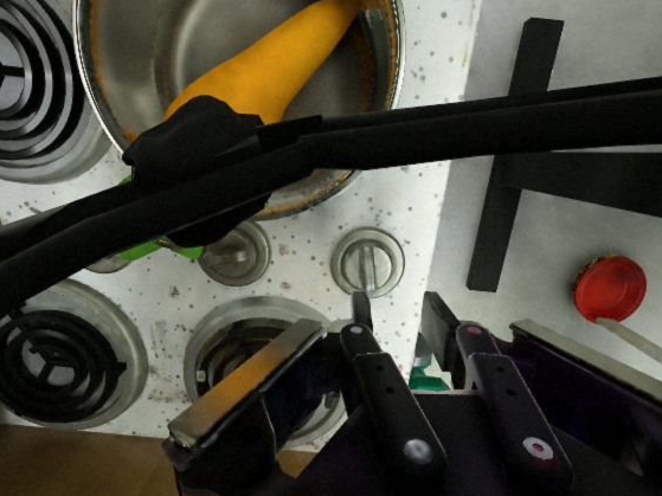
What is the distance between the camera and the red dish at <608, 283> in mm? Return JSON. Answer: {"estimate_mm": 801}
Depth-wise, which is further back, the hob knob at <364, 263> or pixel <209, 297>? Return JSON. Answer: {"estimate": "pixel <209, 297>"}
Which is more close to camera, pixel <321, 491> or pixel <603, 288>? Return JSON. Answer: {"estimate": "pixel <321, 491>"}
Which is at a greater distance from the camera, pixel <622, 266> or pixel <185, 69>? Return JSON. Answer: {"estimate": "pixel <622, 266>"}
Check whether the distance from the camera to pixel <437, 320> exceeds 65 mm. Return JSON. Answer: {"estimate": true}
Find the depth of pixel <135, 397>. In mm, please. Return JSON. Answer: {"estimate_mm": 267}
